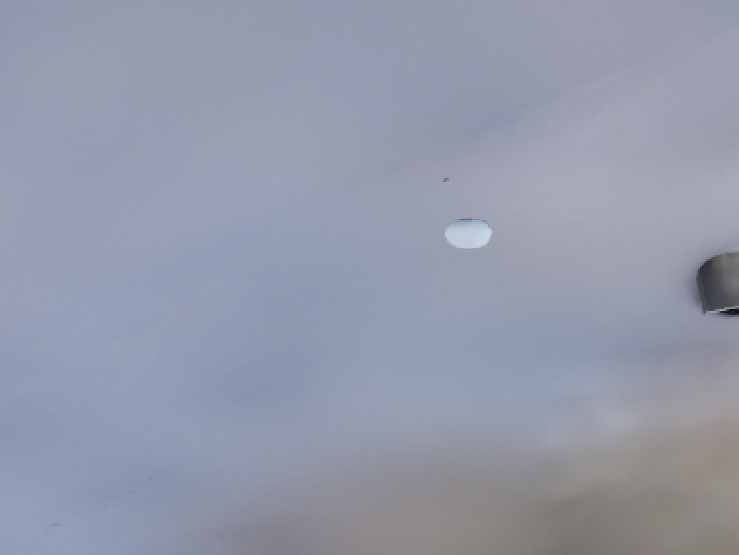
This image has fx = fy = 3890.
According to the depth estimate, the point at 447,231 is 2.10 m from the camera.
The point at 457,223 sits 2.10 m from the camera.
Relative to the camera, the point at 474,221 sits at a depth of 2.09 m.
